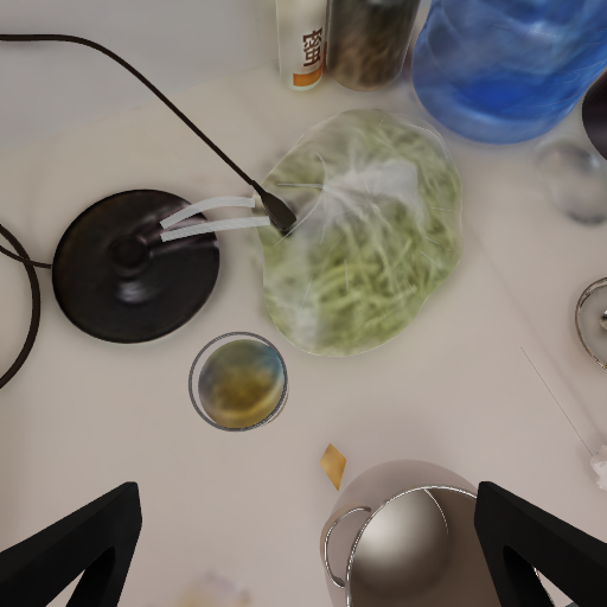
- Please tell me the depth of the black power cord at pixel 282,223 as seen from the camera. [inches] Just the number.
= 13.4
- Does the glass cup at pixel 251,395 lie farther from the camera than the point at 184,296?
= no
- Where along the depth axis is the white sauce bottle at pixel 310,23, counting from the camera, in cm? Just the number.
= 37.2
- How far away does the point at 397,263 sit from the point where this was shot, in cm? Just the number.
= 33.8
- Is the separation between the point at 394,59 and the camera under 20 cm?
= no
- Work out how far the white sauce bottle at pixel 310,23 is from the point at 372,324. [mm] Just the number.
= 290
